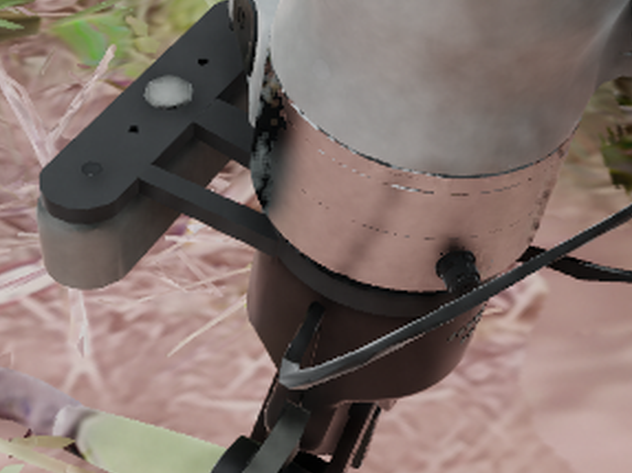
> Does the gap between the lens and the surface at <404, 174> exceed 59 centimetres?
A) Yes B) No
B
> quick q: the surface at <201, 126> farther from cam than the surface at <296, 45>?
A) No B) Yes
B
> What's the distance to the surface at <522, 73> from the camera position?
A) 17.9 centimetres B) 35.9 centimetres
B
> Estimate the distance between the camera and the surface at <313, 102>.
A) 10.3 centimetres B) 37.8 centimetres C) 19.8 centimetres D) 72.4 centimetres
B
